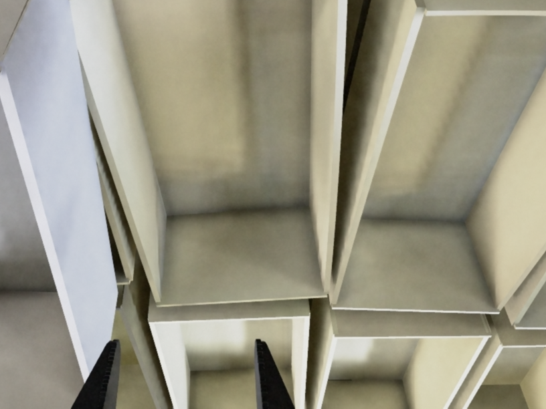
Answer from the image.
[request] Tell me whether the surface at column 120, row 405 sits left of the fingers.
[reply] Yes
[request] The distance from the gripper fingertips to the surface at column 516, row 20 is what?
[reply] Approx. 175 mm
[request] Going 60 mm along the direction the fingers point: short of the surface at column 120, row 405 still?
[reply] Yes
